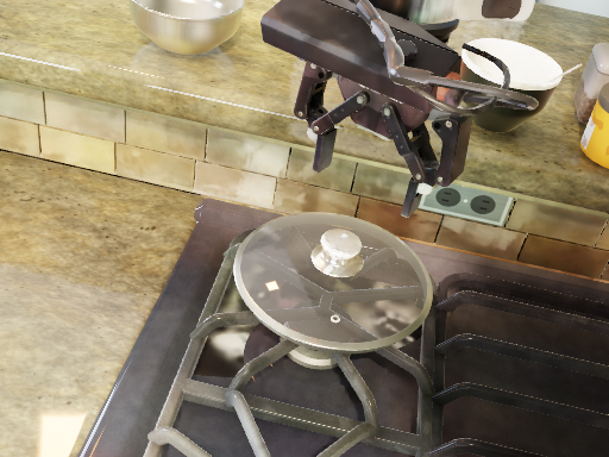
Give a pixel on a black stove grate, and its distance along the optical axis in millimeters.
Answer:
(424, 374), 655 millimeters

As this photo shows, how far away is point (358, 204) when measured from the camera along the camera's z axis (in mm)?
880

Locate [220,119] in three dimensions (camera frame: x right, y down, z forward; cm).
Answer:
(-8.9, -11.6, 78.8)

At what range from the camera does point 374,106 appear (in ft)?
1.933

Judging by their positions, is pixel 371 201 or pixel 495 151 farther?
pixel 371 201

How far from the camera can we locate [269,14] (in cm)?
50.1

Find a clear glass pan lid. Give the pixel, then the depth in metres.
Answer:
[313, 262], 0.696 metres

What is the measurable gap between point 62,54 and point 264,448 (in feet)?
1.554

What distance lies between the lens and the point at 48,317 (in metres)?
0.718

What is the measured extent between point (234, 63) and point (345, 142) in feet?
0.526

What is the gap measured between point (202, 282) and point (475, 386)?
0.997ft

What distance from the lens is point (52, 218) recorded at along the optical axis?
83.1 cm

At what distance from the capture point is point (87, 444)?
612 mm

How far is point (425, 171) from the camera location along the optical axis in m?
0.589

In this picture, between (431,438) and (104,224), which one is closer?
(431,438)

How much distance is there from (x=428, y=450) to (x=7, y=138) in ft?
2.042

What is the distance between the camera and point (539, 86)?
28.53 inches

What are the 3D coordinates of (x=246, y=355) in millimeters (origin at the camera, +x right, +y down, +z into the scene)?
(-57, 125, 731)

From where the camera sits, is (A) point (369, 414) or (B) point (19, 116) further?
(B) point (19, 116)
